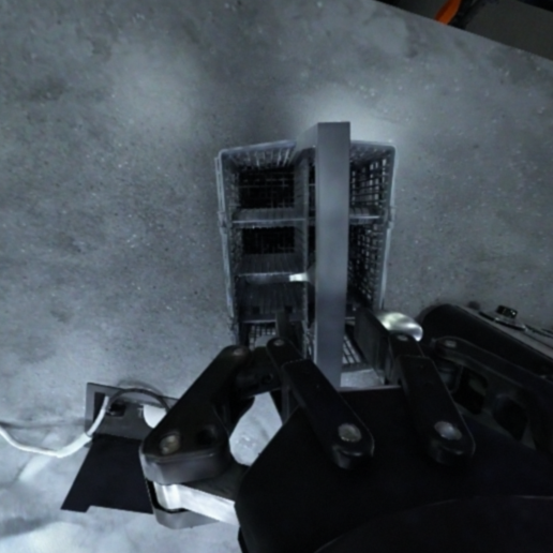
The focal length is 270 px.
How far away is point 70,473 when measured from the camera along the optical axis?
457 mm

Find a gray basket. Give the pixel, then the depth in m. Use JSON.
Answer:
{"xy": [340, 170], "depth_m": 0.140}

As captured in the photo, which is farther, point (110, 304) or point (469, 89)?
point (110, 304)

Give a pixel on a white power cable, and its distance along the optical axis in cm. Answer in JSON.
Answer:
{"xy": [60, 452], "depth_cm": 40.0}

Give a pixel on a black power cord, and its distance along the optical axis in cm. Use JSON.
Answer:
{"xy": [114, 407], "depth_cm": 43.5}

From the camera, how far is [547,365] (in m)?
0.240

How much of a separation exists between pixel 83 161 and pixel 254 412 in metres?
0.432

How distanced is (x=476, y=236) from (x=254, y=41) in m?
0.363

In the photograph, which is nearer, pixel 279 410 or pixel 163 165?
pixel 279 410

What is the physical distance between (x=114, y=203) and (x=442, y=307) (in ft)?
1.507

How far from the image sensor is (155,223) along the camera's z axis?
1.142 feet

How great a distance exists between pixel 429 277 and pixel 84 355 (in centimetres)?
52.4

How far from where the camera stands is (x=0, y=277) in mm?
358

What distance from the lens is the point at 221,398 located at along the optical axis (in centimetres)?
9.3

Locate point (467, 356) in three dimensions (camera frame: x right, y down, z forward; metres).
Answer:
(0.076, 0.033, 0.108)

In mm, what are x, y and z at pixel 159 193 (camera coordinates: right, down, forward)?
(-150, -104, 339)

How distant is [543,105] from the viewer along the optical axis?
1.086 feet

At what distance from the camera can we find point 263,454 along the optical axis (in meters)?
0.069

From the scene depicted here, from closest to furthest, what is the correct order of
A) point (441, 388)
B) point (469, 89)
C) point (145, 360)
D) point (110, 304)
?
point (441, 388) → point (469, 89) → point (110, 304) → point (145, 360)

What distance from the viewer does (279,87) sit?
314 millimetres
